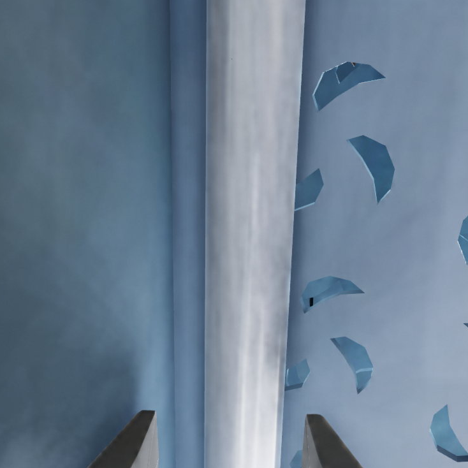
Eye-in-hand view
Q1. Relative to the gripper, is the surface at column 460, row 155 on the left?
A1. No

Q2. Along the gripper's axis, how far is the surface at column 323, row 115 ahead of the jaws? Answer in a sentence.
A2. In the gripper's forward direction, the gap from the tips to the surface at column 323, row 115 measures 1.7 centimeters.

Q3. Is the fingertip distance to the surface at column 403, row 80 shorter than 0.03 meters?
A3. No

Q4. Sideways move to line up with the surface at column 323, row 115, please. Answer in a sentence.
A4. The lateral move that lines the hand up with the surface at column 323, row 115 is 1.6 centimeters right.

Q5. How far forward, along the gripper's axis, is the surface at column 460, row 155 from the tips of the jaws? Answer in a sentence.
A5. The surface at column 460, row 155 lies ahead of the gripper tips, along the gripper axis, by 1.0 centimeters.

